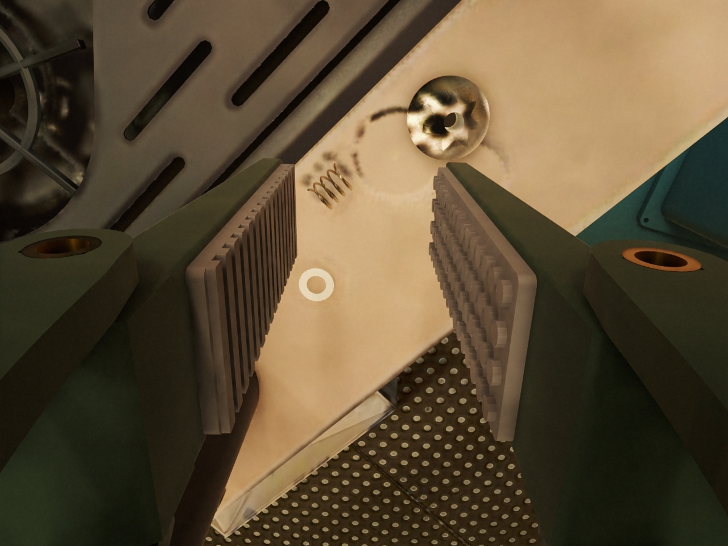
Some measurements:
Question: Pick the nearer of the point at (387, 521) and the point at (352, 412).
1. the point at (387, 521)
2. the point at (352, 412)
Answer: 2

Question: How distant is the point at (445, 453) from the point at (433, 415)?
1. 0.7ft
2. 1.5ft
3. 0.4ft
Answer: 3

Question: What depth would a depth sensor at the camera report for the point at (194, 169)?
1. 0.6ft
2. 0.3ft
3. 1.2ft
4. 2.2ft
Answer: 1

